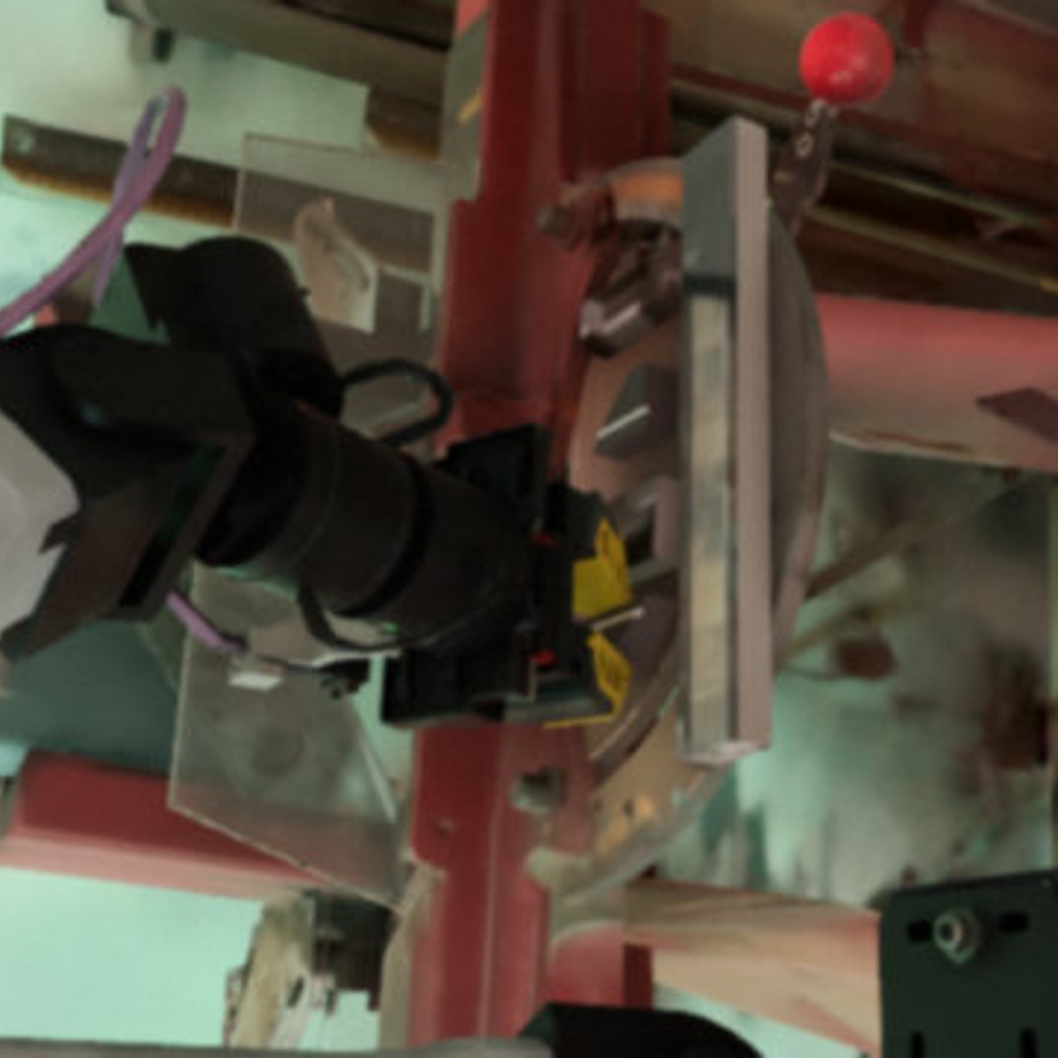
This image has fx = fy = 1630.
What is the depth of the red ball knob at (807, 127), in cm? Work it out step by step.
Real size ≈ 8.7 cm
Endpoints: (770, 191), (871, 18)
Size in pixels = √((871 − 770)² + (191 − 18)²) = 200 px
Depth = focal length × real size / size in pixels = 1630 × 8.7 / 200 = 70.9 cm
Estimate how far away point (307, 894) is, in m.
0.806
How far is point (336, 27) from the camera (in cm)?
120.1
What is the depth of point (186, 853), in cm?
75.0
